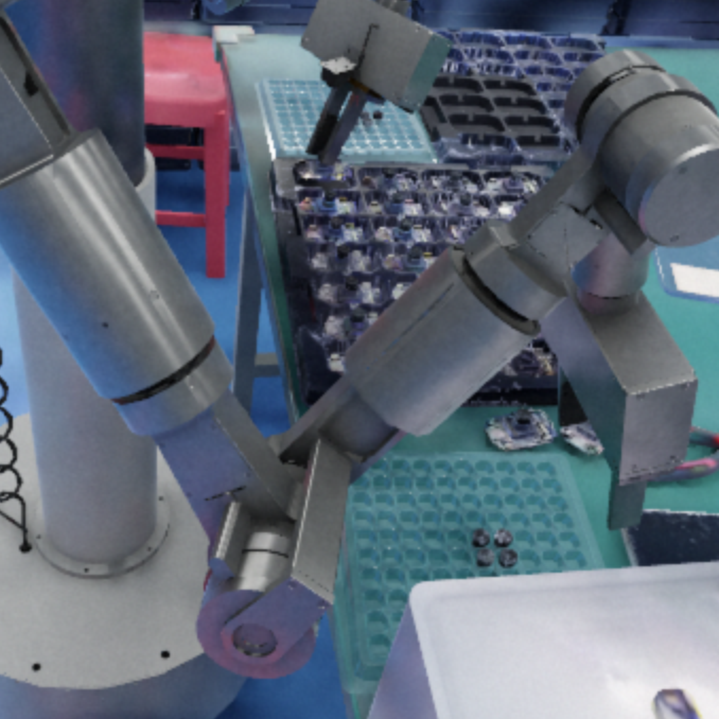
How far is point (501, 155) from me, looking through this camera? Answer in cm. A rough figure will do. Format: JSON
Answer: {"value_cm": 122}
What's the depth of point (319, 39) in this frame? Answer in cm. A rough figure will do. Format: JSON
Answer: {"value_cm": 106}
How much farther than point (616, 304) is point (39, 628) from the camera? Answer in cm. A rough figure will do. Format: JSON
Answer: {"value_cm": 63}
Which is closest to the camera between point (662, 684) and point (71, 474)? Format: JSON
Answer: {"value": "point (662, 684)"}
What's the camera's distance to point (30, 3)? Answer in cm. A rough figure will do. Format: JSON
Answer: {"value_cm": 76}
